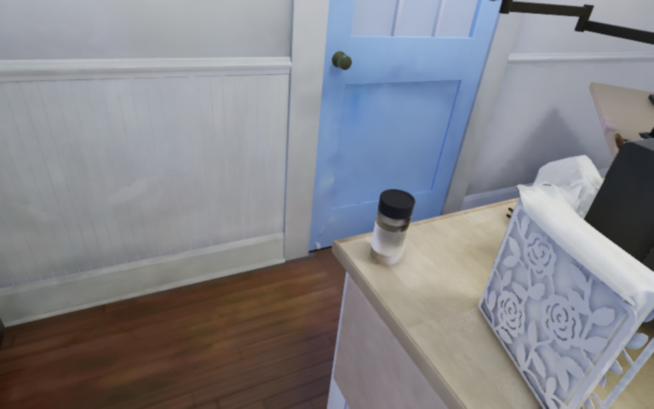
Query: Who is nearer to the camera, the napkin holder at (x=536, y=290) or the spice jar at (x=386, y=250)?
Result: the napkin holder
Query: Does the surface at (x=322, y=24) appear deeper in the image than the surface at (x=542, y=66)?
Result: nope
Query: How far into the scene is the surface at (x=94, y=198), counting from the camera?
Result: about 138 centimetres
